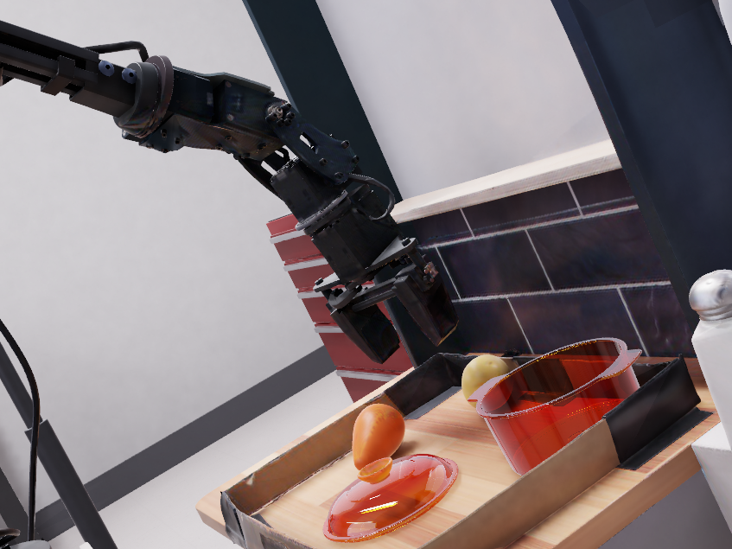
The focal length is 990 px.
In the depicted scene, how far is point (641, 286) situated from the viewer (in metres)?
0.58

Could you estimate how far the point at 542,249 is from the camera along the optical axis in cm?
64.5

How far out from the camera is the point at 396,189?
0.78 metres

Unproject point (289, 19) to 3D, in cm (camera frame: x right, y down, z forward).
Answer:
(-5.7, -18.9, 73.5)

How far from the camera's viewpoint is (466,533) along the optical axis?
44.5 cm

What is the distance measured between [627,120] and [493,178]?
6.56 inches

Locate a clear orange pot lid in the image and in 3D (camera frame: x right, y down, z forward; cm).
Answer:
(360, 512), at (-0.3, 12.9, 53.9)

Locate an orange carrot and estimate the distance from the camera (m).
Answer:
(382, 428), 0.635 m

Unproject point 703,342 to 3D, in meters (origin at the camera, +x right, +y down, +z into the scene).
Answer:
(0.143, 0.029, 0.421)

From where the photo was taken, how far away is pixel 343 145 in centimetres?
61.6

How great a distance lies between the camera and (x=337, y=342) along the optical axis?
2.53 metres

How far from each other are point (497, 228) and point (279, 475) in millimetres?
225

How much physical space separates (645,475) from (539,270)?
0.736ft

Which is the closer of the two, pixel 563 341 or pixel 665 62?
pixel 665 62

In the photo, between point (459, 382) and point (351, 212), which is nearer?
point (351, 212)

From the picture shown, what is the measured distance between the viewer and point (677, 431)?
484mm

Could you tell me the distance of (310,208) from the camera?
609 millimetres

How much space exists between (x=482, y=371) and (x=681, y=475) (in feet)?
0.60

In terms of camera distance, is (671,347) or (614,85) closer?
(614,85)
